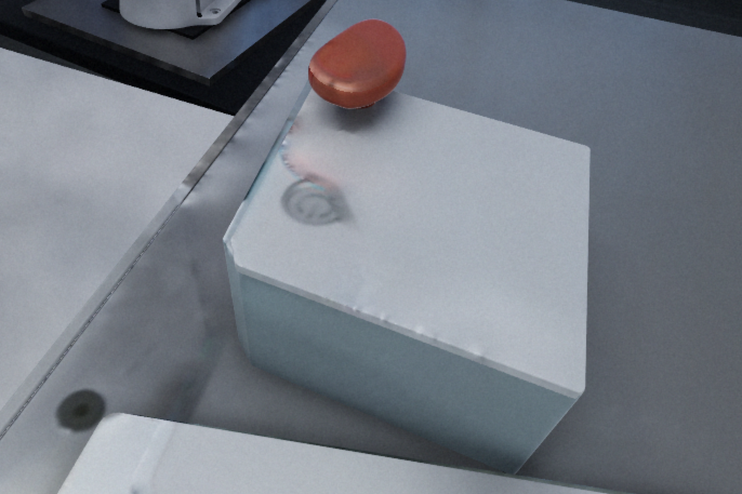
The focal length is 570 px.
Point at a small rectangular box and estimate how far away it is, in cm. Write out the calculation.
Position in the image: (403, 228)
Edges: (261, 165), (586, 324)
Span in pixels = √((586 − 261)² + (324 − 165)²) = 362 px
Physical span ≈ 11.4 cm
Depth = focal length × physical span ÷ span in pixels = 570 × 11.4 ÷ 362 = 18.0 cm
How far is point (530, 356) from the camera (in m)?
0.153
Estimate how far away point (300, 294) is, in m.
0.164
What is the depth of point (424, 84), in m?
0.341
